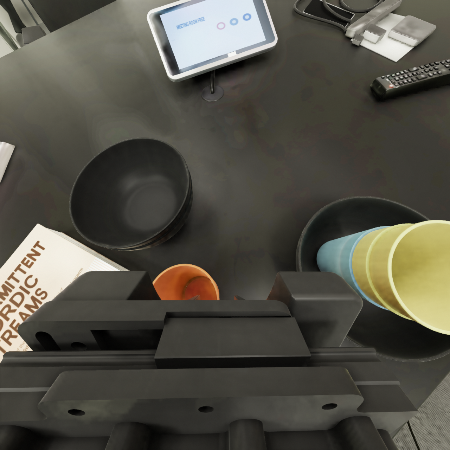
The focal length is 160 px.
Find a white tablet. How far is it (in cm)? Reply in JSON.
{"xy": [228, 33], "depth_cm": 36.3}
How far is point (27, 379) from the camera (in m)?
0.030
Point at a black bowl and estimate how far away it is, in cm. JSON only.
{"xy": [119, 189], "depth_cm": 28.1}
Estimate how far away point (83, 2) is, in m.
0.762
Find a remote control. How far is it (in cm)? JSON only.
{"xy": [405, 85], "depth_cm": 31.0}
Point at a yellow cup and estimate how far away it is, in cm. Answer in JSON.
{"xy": [363, 281], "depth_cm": 13.8}
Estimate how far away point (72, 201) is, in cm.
22.3
